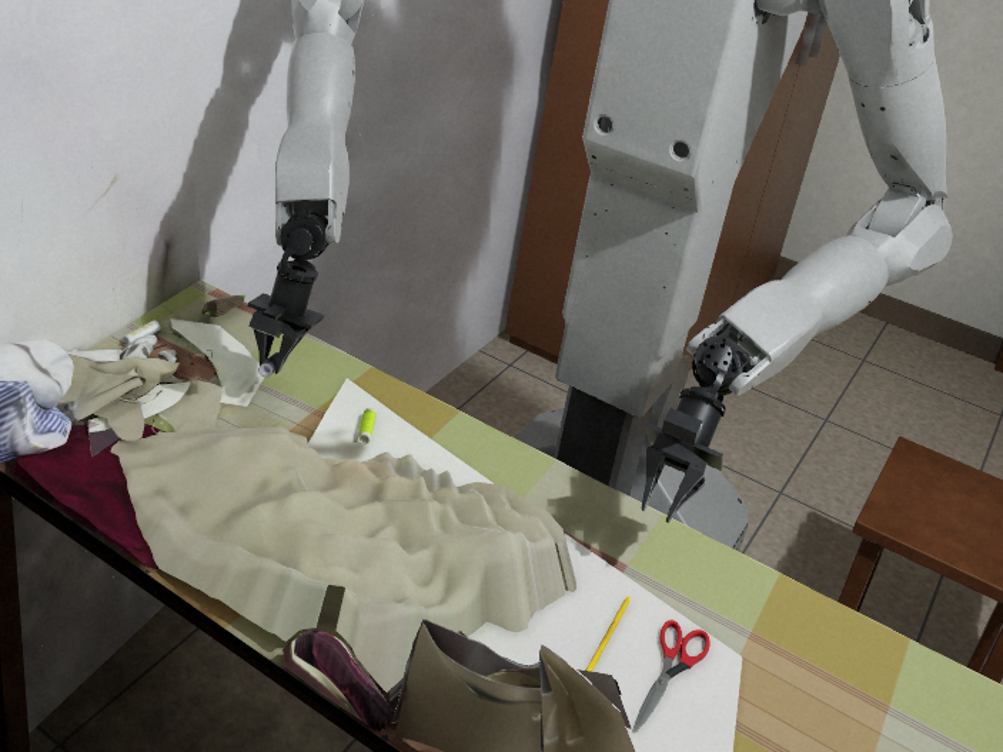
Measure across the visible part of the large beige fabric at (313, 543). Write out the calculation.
Real size: about 56.4 cm
Edge pixels: (127, 479), (530, 618)
Apparent size = sqrt((530 - 127)^2 + (618 - 479)^2) = 426 px
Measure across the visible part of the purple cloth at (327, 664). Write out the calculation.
Real size: about 13.3 cm
Edge pixels: (294, 639), (389, 711)
Apparent size = sqrt((389 - 294)^2 + (711 - 639)^2) = 119 px
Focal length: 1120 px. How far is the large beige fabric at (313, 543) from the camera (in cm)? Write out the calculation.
Distance = focal length * real size / apparent size = 1120 * 56.4 / 426 = 148.3 cm
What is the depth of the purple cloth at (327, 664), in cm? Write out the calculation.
Distance = focal length * real size / apparent size = 1120 * 13.3 / 119 = 125.2 cm
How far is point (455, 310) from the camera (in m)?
3.029
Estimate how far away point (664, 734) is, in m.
1.276
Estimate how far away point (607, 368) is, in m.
1.851
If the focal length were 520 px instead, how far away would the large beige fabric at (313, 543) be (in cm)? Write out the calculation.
Distance = focal length * real size / apparent size = 520 * 56.4 / 426 = 68.8 cm
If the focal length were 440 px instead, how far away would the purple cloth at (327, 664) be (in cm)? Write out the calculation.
Distance = focal length * real size / apparent size = 440 * 13.3 / 119 = 49.2 cm
